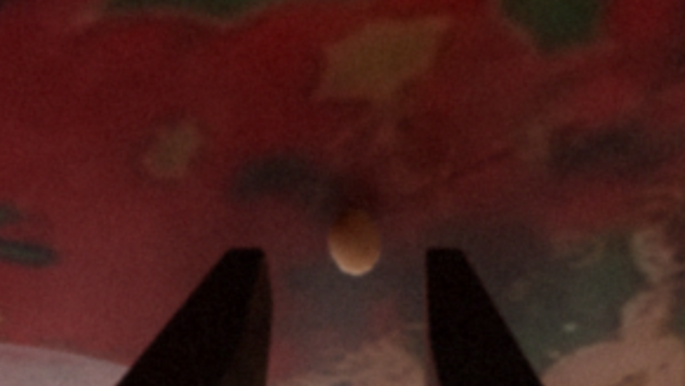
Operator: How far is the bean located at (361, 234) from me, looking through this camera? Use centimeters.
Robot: about 9.9 centimeters
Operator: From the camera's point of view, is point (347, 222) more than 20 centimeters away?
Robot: no
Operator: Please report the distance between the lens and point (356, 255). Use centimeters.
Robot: about 10.1 centimeters
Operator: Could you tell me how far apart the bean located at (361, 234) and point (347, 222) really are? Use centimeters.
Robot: about 0.2 centimeters
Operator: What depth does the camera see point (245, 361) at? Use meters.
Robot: about 0.088 meters
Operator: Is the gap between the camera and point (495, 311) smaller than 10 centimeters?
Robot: yes
